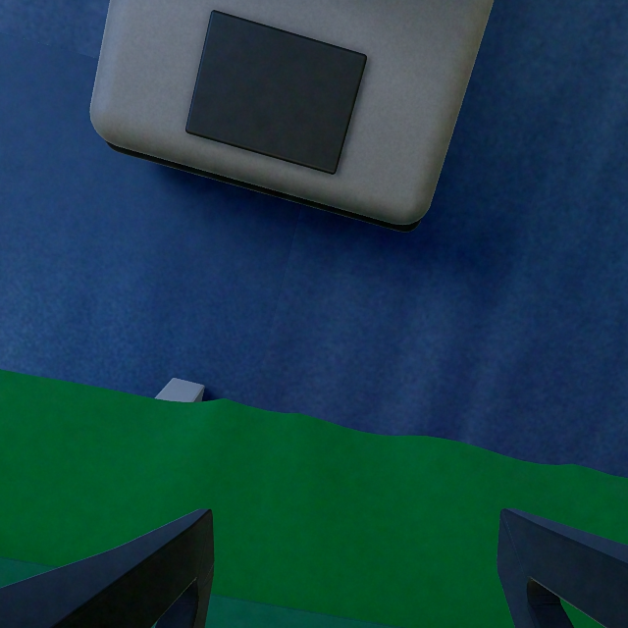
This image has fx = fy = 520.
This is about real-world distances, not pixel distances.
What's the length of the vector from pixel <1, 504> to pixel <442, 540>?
Approximately 22.1 centimeters.
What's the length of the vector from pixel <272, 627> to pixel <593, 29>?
Approximately 96.5 centimeters.
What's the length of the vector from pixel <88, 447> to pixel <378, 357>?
Approximately 65.9 centimeters.
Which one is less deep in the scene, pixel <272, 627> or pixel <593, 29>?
Pixel <272, 627>.
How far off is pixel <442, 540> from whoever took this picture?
Approximately 28.4 centimeters.
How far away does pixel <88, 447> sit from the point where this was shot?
Approximately 31.6 centimeters.
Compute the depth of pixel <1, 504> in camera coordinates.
Approximately 24.4 centimeters.
